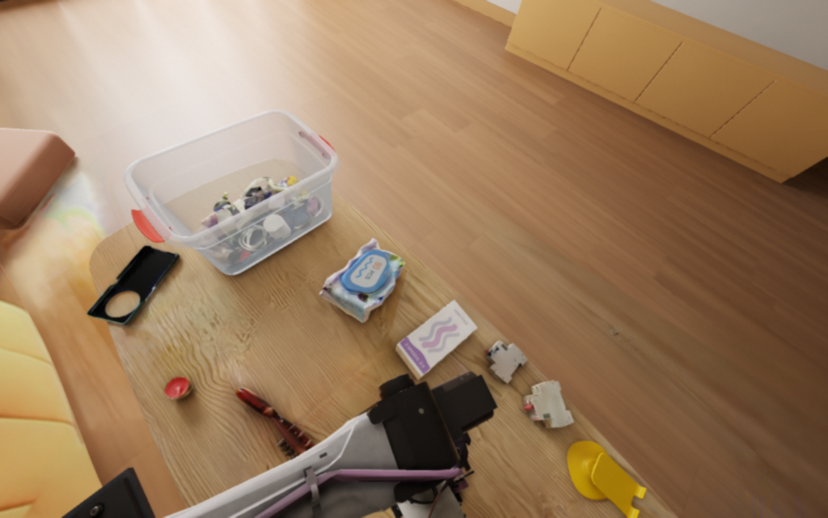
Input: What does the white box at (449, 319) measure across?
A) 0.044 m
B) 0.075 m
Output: B) 0.075 m
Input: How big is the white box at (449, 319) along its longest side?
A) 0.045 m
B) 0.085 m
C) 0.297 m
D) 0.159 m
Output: D) 0.159 m
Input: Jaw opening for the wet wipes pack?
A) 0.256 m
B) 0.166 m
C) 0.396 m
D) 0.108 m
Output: D) 0.108 m
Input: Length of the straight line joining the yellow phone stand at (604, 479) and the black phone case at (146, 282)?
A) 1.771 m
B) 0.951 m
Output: B) 0.951 m
